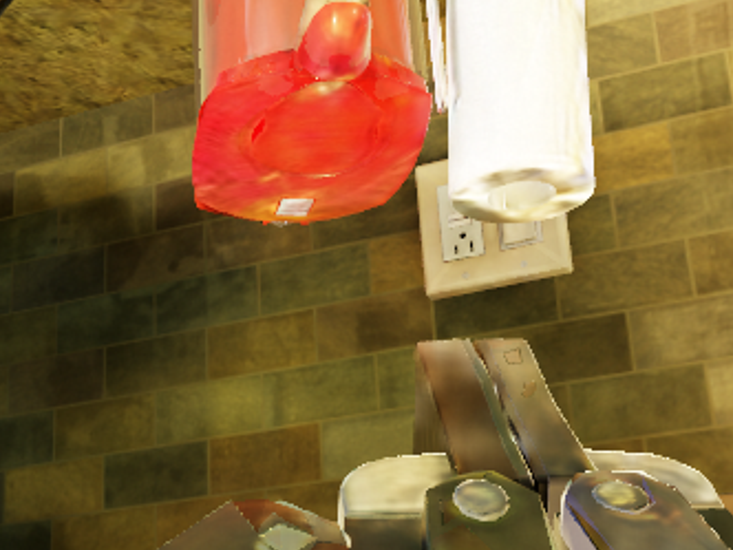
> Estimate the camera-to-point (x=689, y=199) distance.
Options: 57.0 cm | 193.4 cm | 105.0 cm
105.0 cm
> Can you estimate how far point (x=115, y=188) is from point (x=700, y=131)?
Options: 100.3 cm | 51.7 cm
51.7 cm
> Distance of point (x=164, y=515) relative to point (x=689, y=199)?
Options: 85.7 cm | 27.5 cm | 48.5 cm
48.5 cm
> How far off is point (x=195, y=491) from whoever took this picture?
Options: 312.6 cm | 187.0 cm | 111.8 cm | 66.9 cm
111.8 cm
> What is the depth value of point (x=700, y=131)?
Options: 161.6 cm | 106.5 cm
106.5 cm
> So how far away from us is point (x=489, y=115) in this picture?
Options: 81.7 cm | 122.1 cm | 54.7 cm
81.7 cm
